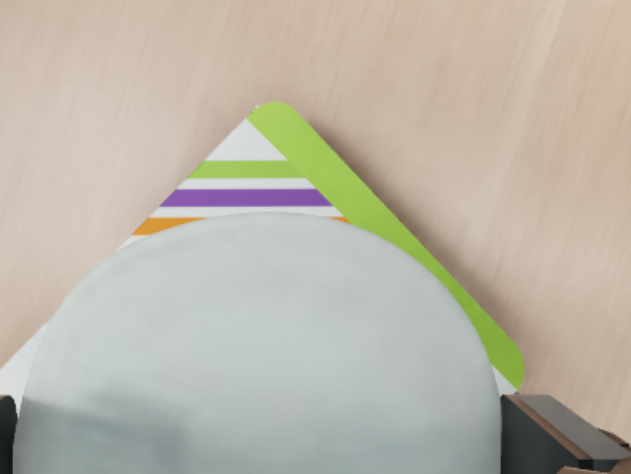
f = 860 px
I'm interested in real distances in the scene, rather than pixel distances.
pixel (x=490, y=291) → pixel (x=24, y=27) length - 16.3 cm
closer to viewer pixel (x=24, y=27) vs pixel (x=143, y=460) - pixel (x=143, y=460)
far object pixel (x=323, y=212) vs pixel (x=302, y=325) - pixel (x=323, y=212)
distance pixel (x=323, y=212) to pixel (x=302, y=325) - 11.6 cm
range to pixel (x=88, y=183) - 26.3 cm
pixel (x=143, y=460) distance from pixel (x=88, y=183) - 15.2 cm
